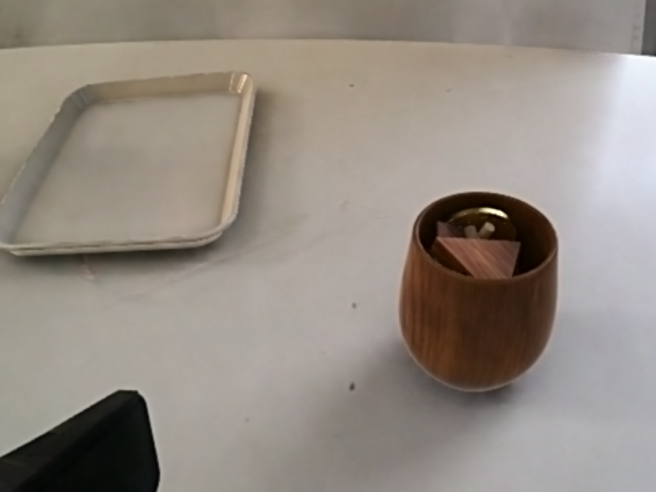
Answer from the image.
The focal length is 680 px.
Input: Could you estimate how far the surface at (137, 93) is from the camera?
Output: roughly 58.6 cm
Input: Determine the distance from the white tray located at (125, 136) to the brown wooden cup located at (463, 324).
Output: roughly 35.7 cm
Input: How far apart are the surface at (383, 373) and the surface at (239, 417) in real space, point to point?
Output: roughly 7.5 cm
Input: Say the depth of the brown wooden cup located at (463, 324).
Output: roughly 28.2 cm
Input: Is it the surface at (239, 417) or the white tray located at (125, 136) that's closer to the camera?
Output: the surface at (239, 417)
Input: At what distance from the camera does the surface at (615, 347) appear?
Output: roughly 33.9 cm
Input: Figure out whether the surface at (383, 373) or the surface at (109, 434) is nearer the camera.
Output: the surface at (109, 434)
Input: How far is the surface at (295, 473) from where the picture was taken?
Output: roughly 29.6 cm
